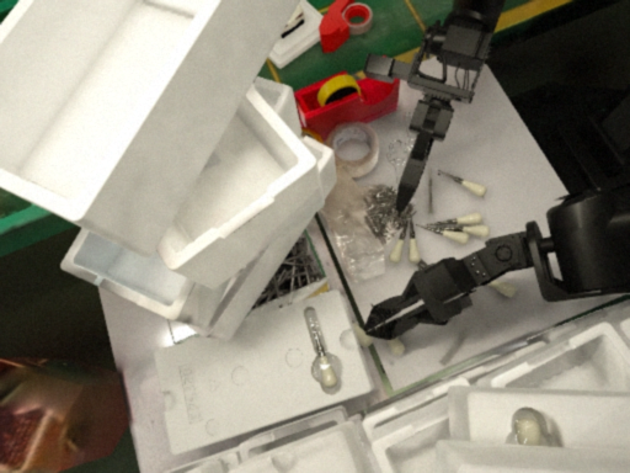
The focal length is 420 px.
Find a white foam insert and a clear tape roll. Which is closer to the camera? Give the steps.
White foam insert: at (247, 396), depth ~ 66.2 cm
Clear tape roll: at (357, 165), depth ~ 81.3 cm
Comparison: 66.2 < 81.3
Answer: white foam insert
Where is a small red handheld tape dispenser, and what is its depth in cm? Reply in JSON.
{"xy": [334, 26], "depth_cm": 92.9}
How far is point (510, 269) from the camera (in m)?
0.532
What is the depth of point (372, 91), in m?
0.864
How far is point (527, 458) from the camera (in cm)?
34.4
